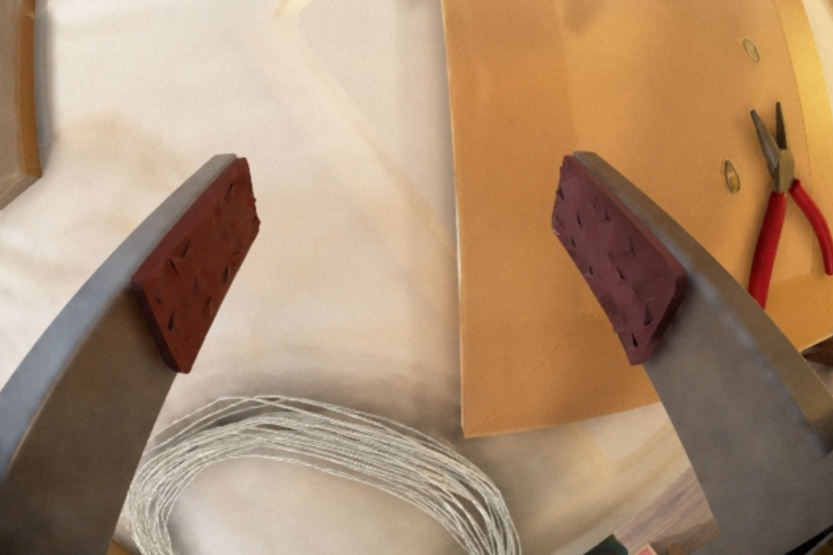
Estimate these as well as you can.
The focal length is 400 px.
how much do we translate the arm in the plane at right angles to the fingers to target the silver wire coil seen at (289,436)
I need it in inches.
Left by 1.8 inches / down by 4.4 inches

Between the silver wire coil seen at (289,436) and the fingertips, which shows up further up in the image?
The fingertips

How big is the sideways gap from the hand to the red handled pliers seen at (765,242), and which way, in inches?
Right by 6.9 inches

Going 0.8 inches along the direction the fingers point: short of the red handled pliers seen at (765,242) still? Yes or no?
Yes

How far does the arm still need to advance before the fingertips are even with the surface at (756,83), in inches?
3.4 inches

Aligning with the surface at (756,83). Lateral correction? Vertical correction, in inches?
Right by 7.4 inches / up by 1.1 inches

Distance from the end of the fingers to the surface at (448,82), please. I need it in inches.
3.5 inches

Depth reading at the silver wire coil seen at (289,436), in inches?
5.5 inches

